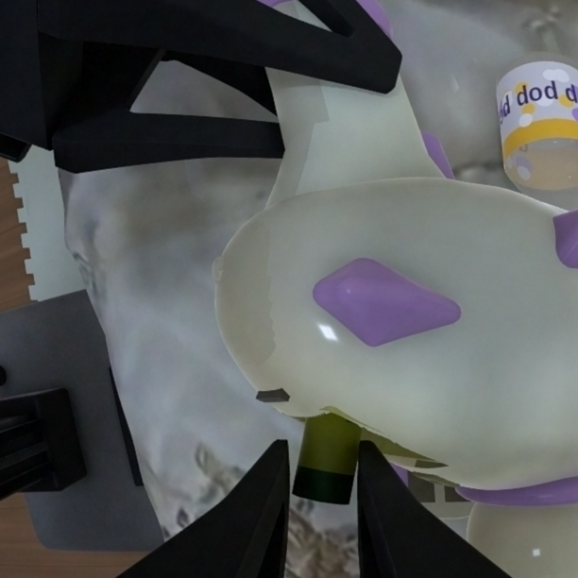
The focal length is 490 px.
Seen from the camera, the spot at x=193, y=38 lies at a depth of 8.8 centimetres.
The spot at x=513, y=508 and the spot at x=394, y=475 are 5.1 centimetres apart.
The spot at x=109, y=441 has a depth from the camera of 74.7 centimetres.
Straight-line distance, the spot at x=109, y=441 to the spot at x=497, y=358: 77.8 centimetres.
